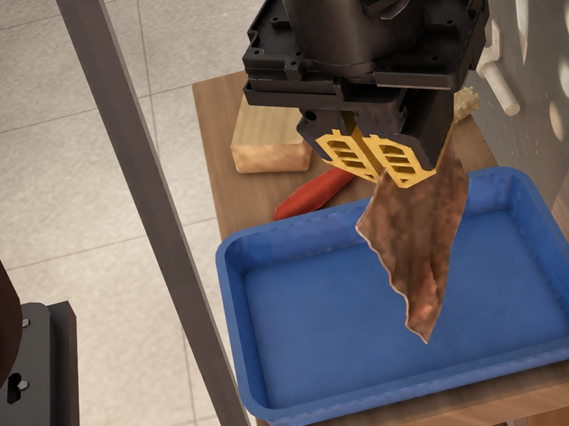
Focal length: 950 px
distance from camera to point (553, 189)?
976 millimetres
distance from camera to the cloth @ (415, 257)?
523 millimetres
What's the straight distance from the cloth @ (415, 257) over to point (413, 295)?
21 millimetres
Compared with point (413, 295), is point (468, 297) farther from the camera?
Yep
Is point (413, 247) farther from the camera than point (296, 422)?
Nope
